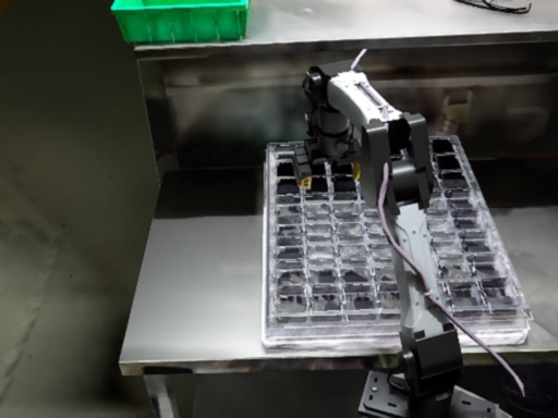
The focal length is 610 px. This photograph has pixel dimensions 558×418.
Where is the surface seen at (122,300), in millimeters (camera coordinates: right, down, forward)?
(-578, 341, 2265)

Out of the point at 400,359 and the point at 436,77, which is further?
the point at 436,77

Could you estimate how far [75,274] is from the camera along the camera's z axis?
238.1 cm

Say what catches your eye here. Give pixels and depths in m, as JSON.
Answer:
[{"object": "black square block", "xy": [459, 181], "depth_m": 1.296}, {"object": "dark square block", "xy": [340, 184], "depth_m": 1.305}]

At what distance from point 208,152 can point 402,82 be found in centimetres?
49.0

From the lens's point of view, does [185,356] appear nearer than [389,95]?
Yes

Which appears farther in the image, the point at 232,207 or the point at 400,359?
the point at 232,207

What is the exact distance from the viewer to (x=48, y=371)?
6.668ft

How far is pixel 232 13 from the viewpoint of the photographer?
107.9 cm

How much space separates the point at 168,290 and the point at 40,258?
1.459 m

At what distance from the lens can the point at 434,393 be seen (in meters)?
0.915

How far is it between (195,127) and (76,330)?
3.537 ft

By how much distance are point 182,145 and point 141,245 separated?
110.7 cm

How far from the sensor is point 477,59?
4.384 feet

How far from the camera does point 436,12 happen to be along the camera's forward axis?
45.50 inches

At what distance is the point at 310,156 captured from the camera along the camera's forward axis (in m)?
1.174

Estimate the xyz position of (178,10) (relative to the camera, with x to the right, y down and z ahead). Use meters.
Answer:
(-0.176, -0.347, 1.068)

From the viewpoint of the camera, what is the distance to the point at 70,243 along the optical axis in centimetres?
252.6
